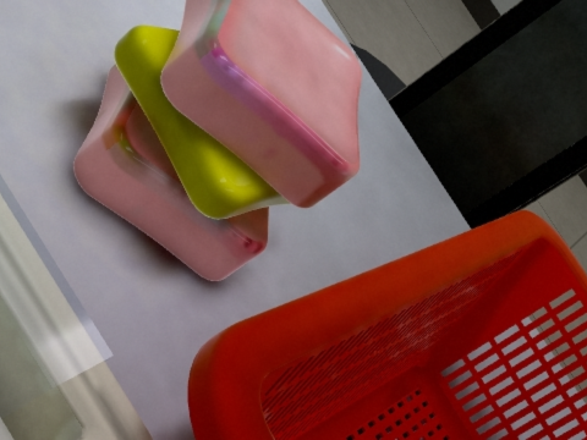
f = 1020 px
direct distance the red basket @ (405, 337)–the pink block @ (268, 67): 13 cm.
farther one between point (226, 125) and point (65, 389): Point (226, 125).
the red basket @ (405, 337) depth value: 44 cm.
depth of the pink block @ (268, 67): 42 cm.
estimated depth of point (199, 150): 42 cm.
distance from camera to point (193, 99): 40 cm.
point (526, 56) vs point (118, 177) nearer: Point (118, 177).
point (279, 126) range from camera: 41 cm.
